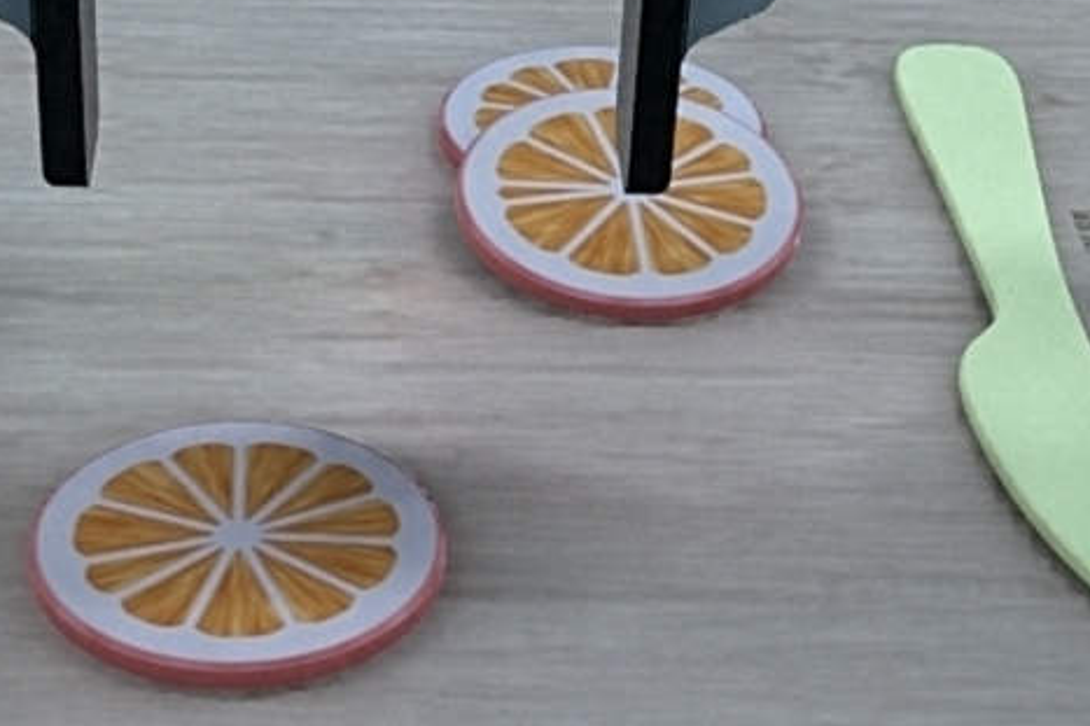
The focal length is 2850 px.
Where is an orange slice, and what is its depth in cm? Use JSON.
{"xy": [554, 155], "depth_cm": 48.3}
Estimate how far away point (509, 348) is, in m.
0.45
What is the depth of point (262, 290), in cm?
46.3
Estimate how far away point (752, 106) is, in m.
0.51
